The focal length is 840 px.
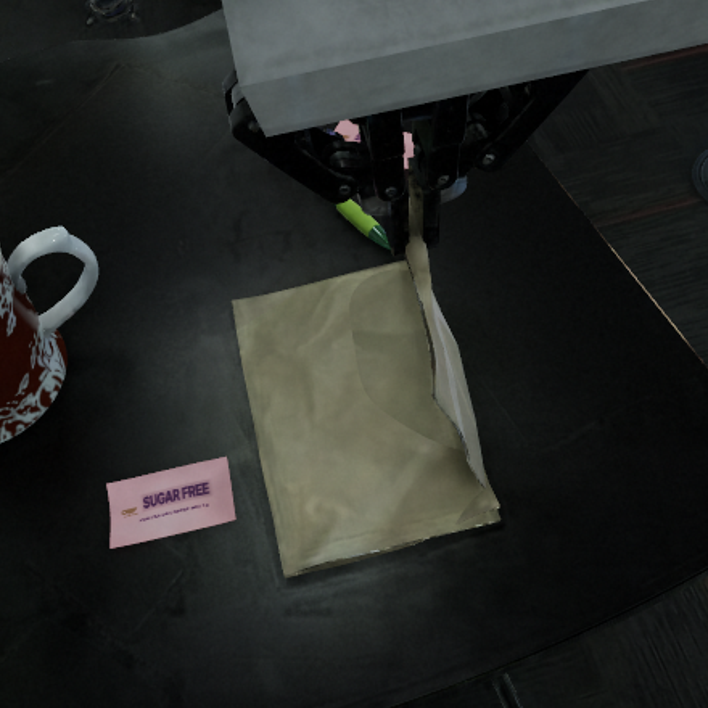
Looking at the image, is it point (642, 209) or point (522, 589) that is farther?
point (642, 209)

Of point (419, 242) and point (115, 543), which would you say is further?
point (115, 543)

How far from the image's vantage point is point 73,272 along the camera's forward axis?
1.687ft

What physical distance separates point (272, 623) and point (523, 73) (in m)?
0.29

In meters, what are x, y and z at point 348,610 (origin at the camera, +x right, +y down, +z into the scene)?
(-0.003, 0.117, 0.390)

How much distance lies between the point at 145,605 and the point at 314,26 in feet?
1.02

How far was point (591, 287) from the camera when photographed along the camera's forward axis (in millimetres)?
474

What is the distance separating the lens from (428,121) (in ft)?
0.99

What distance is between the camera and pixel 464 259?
492mm

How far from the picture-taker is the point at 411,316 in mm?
462

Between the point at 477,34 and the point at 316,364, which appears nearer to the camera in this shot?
the point at 477,34

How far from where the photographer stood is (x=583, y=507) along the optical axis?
0.41 meters

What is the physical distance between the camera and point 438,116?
0.952 feet

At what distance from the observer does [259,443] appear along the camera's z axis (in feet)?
1.43

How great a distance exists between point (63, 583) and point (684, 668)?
1150 mm

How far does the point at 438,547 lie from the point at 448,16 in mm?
286

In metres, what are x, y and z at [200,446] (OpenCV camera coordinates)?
(-0.080, 0.048, 0.442)
